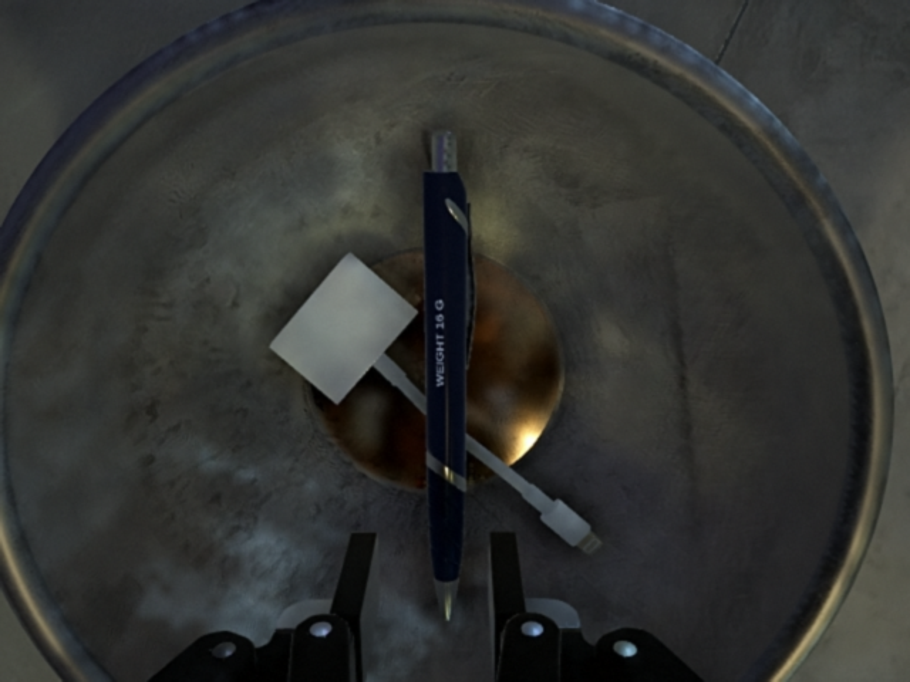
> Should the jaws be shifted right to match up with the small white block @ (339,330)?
no
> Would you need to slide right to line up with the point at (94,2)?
no
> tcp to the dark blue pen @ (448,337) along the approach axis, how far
0.4 in
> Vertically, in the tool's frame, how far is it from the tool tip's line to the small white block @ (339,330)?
up by 2.3 in
